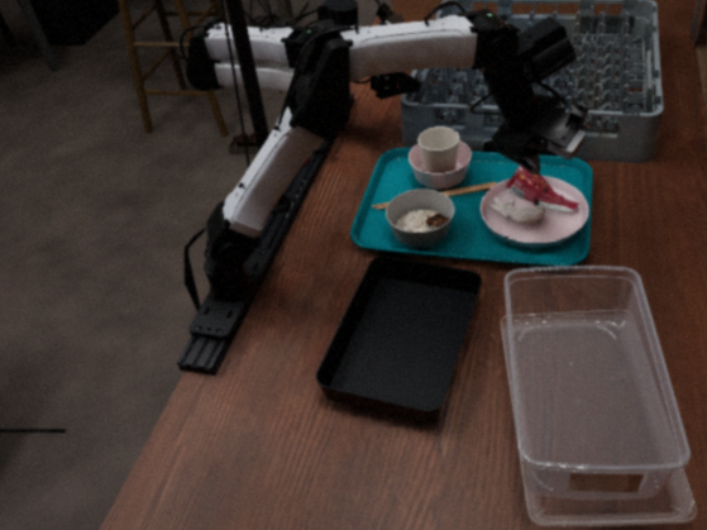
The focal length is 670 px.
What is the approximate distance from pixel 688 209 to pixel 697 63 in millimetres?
518

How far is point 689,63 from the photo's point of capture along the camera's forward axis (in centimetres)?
149.4

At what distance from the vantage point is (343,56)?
0.85 meters

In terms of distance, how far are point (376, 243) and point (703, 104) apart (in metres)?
0.77

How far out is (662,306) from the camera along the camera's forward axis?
1012 mm

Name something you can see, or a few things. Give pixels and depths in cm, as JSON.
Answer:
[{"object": "white cup", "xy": [434, 157], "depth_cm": 123.0}, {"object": "pale pink plate", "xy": [549, 227], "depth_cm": 115.7}, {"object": "black bin", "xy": [376, 339], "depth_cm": 103.3}, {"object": "grey bowl", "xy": [420, 240], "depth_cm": 113.9}, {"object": "red candy wrapper", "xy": [543, 194], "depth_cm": 118.6}, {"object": "clear plastic bin", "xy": [582, 383], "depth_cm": 92.2}]

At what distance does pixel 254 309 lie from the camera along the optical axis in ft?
3.67

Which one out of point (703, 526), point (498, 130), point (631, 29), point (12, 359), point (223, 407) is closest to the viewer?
point (703, 526)

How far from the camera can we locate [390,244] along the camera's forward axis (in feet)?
3.88

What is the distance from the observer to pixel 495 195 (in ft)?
4.03

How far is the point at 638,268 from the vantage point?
3.524 ft

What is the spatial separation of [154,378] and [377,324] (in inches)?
45.98

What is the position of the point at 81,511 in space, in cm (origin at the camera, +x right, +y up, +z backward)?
(-69.5, -63.1, -172.5)

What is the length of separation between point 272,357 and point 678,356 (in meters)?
0.60

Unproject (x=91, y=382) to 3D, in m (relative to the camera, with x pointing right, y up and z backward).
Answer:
(-0.785, -0.353, -2.029)

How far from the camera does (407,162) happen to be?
53.12 inches

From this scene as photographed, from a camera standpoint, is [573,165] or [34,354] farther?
[34,354]

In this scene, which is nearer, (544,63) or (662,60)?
(544,63)
